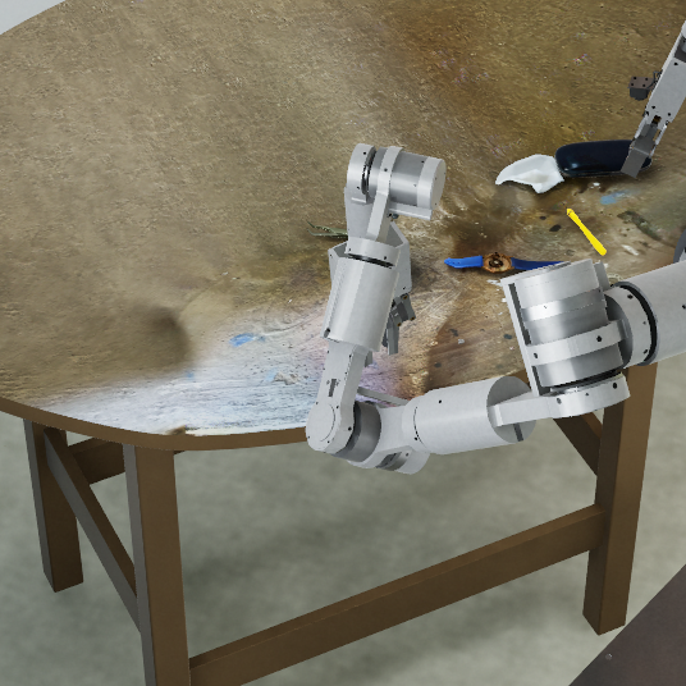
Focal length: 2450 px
**please estimate depth for the white tissue @ (536, 172)
Use metres. Round it. Tell me briefly.**
About 3.5 m.

**In the actual world, the white tissue @ (536, 172) is how far from the watch @ (492, 261), in metres? Round it. Tell me briefly.**
Roughly 0.2 m in a straight line.

**Camera-to-glossy black case @ (568, 161) range, in metres? Round it. Tell me briefly.**
3.5 m, roughly.

**Range to the watch @ (492, 261), in metres? Round it. Tell me briefly.**
Approximately 3.4 m.

**How far does the camera sit from point (580, 47), in metres? Round it. Answer in a sentence.**
The camera is 3.7 m from point (580, 47).

**Is point (595, 159) less than 7 m from the camera? Write 1 for yes and 0 for no.**
1

**What's the depth to point (506, 600), in metres? Round it. Tell me briefly.**
Estimated at 4.2 m.

